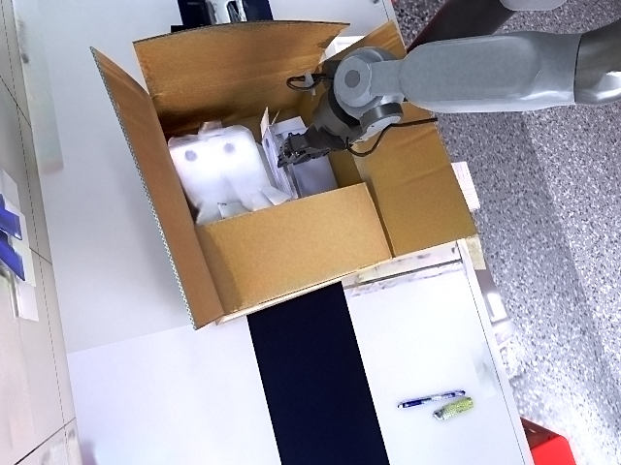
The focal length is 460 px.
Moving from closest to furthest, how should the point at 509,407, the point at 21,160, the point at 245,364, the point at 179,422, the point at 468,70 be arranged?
the point at 468,70 < the point at 21,160 < the point at 179,422 < the point at 245,364 < the point at 509,407

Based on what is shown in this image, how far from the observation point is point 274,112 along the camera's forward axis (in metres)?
0.965

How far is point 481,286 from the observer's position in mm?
1637

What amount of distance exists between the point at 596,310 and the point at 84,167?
84.76 inches

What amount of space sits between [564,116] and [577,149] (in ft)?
0.591

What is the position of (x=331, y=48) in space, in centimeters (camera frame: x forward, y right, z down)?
(101.6, 4.6, -40.8)

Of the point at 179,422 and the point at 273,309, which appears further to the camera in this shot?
the point at 273,309

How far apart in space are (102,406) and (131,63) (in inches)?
25.08

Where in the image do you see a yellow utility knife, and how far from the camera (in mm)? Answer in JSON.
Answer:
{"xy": [442, 414], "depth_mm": 915}

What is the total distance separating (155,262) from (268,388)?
1.010ft

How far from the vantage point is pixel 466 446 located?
92.2cm

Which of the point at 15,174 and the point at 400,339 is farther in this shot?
the point at 400,339

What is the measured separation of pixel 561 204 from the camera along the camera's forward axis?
215.1cm

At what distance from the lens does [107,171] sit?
838 millimetres

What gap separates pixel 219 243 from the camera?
705 millimetres

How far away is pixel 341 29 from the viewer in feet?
2.406

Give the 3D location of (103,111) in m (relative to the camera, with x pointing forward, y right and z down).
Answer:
(0.862, -0.390, -0.228)

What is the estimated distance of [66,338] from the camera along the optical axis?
2.480 ft

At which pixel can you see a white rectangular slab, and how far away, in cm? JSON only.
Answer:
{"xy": [244, 161], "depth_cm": 80.5}
